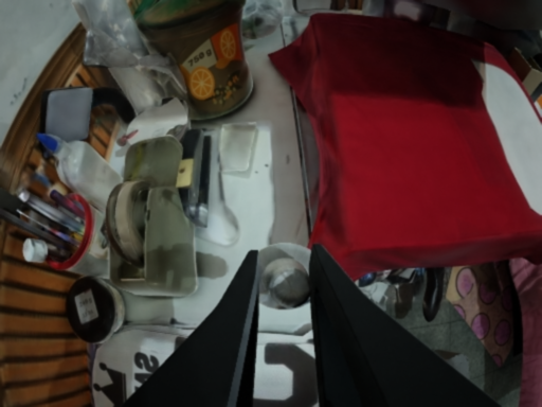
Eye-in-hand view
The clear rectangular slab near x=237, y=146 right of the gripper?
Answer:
no
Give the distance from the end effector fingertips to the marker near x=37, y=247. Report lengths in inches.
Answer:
about 9.3 inches
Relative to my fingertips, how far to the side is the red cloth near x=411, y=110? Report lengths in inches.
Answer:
right: 6.1 inches
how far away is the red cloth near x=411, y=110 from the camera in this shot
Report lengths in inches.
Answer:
about 9.9 inches
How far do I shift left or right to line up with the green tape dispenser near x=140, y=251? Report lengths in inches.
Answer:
left: 5.1 inches
